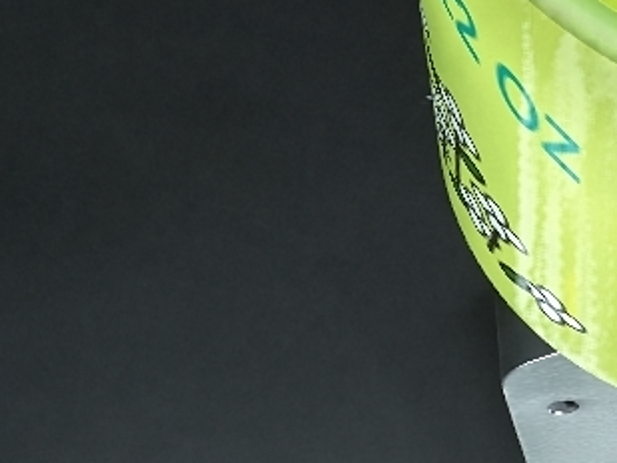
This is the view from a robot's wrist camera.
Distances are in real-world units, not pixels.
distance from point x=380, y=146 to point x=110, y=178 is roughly 50 millimetres
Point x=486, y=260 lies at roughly 219 millimetres from the camera.
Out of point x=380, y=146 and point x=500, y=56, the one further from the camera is point x=380, y=146.
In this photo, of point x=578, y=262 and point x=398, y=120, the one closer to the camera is point x=578, y=262.
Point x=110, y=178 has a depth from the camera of 331 millimetres.
